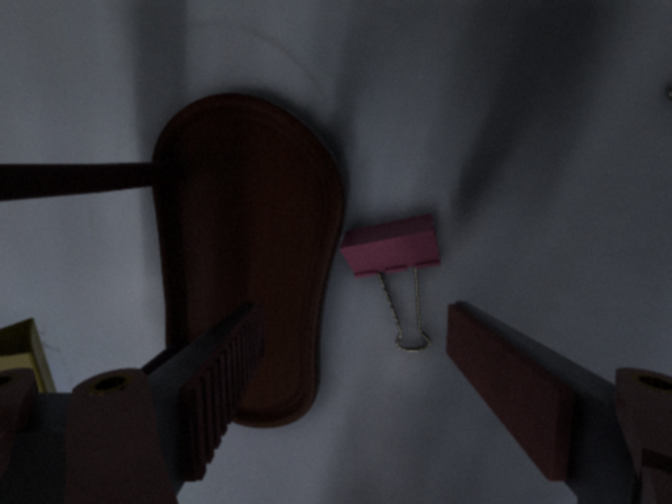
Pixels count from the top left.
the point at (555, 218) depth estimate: 154 mm
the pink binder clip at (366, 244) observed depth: 164 mm
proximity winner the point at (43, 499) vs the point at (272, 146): the point at (43, 499)
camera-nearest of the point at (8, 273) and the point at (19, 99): the point at (19, 99)
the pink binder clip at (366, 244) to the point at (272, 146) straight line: 81 mm
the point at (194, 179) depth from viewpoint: 202 mm
